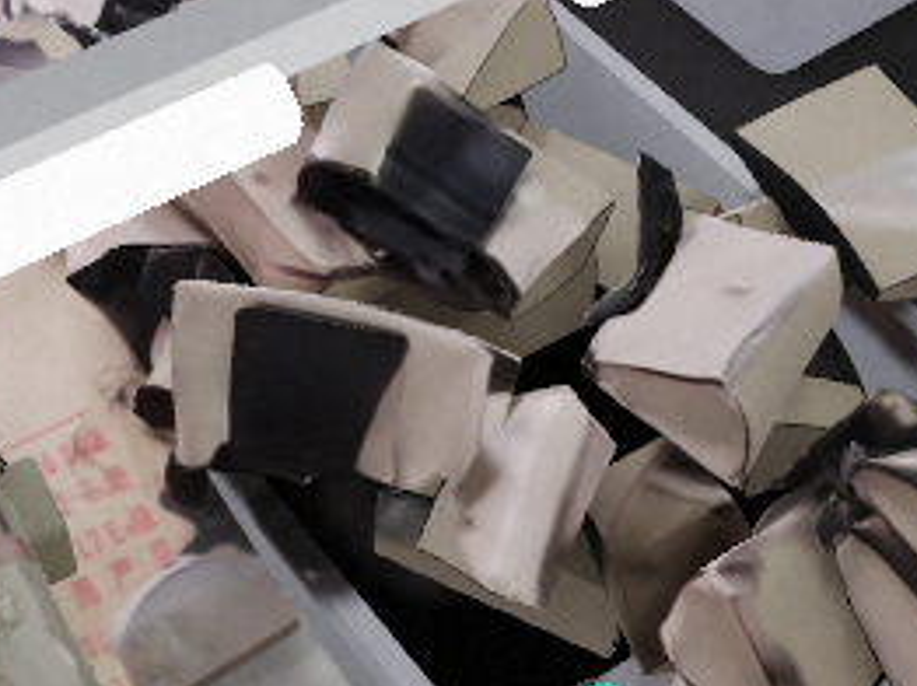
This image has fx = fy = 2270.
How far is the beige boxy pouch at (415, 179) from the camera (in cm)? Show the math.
Real size ≈ 27.6 cm
Edges: (325, 116), (564, 283)
Size in pixels = sqrt((564 - 325)^2 + (283 - 116)^2) = 292 px
Distance = focal length * real size / size in pixels = 2270 * 27.6 / 292 = 214.6 cm
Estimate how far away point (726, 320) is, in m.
1.939
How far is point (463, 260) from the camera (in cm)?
210.9
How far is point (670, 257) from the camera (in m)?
2.039
